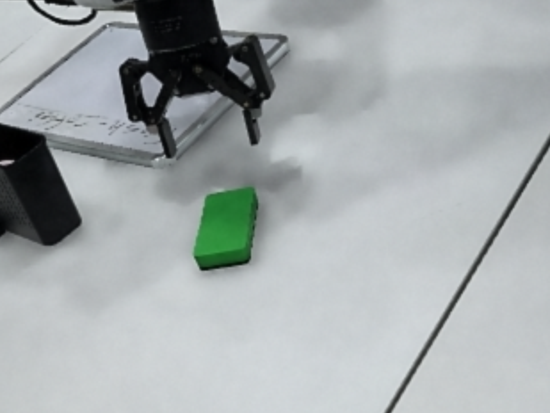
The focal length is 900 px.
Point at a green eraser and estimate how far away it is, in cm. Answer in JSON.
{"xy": [216, 244], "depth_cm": 89.0}
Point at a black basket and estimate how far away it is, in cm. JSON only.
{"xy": [34, 178], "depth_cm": 95.6}
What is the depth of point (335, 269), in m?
0.845
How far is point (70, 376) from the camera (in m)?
0.842
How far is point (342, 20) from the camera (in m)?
1.204
